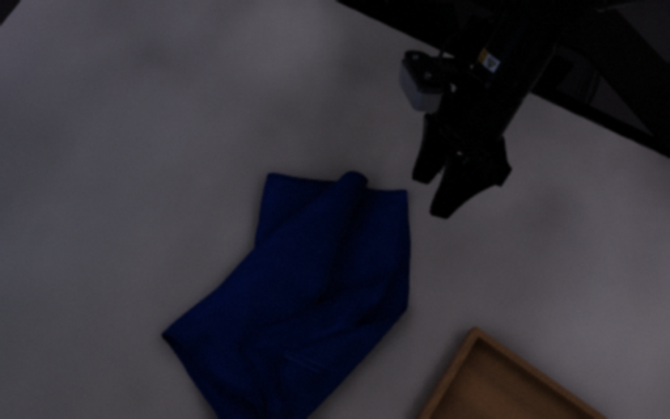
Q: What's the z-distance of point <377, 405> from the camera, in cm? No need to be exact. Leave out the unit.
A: 73
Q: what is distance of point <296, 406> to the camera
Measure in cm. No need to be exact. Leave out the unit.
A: 69
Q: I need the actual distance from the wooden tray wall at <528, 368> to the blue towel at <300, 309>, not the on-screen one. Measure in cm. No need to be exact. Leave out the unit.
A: 25
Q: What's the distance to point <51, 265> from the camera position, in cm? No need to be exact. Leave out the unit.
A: 74
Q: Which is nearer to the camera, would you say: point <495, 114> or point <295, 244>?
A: point <495, 114>
